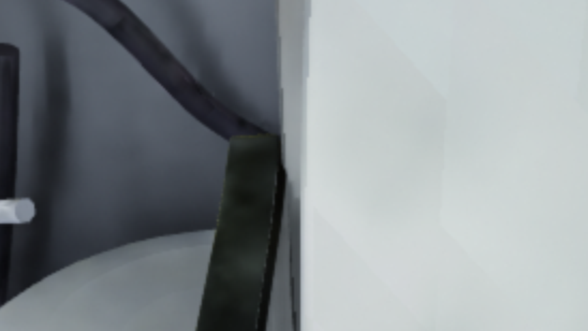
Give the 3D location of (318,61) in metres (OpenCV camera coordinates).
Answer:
(0.002, -0.009, 0.080)

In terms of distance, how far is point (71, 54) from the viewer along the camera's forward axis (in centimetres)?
20.5

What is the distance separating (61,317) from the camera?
0.157 meters

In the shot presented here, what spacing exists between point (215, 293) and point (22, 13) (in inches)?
4.96

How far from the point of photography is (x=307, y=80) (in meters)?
0.080

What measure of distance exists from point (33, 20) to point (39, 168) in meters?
0.032

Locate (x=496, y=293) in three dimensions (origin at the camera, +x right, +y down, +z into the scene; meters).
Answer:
(0.018, 0.011, 0.085)

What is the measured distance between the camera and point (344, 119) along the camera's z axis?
0.081 metres

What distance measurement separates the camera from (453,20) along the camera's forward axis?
7.9 centimetres

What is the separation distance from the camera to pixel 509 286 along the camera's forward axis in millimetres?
85

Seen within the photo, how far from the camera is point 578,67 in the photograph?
0.080 meters

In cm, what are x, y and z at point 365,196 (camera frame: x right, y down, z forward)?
(0.6, 0.3, 8.3)

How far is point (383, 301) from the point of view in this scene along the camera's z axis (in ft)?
0.281

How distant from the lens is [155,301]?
0.164 m
